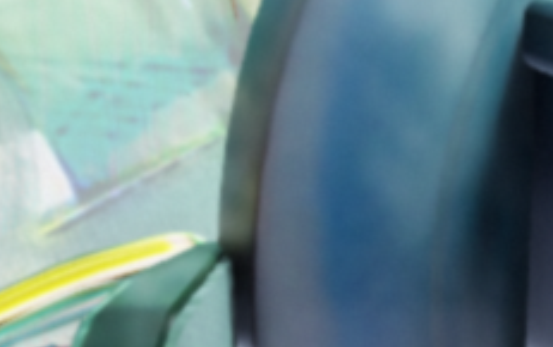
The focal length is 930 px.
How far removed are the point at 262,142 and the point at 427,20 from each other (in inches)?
0.82

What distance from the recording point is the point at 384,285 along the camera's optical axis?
101 mm

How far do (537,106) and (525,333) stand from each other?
27mm

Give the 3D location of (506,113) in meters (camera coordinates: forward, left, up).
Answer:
(0.097, -0.024, 0.006)

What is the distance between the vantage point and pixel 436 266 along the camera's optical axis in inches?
3.99

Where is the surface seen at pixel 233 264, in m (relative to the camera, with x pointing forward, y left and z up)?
(0.103, 0.004, -0.010)

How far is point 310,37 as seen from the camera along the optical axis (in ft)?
0.302

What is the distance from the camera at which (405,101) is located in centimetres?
9.6

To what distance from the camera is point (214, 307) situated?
3.65 inches

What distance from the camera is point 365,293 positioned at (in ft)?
0.332

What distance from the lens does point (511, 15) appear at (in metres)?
0.094

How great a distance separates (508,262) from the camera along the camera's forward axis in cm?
10.1

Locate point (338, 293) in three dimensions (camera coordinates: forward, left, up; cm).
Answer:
(10.0, -0.7, -1.3)

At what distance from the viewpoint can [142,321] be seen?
0.259 ft
